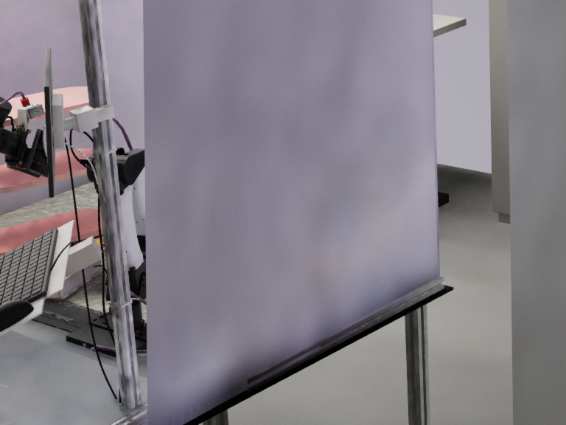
Prompt: how much deeper in the frame is pixel (329, 137) than pixel (154, 1)
(Unit: meters) Tell me briefly.
Response: Just about 0.61 meters.

Prompt: If I drew a straight line from pixel (94, 89) to pixel (272, 333), how long would it be, in meters? Tell me briefly.
Response: ~0.76 meters

Prompt: Which has the lower depth value, pixel (118, 50) or pixel (273, 234)? Tell me briefly.
Response: Pixel (273, 234), I think.

Prompt: How far does pixel (532, 56) lie from the point of view of this shot, in meters? Tell me briefly.
Response: Its depth is about 4.23 meters.

Prompt: What is the distance between the camera and pixel (94, 89), in meters? Tell me briefly.
Response: It's 3.30 meters away.

Prompt: Estimate depth: pixel (272, 333). (Unit: meters) Tell me briefly.
Response: Roughly 3.77 meters from the viewpoint.

Prompt: Using depth, how far is pixel (532, 56) from pixel (273, 234), in meters? Tell me briefly.
Response: Straight line: 0.91 meters.

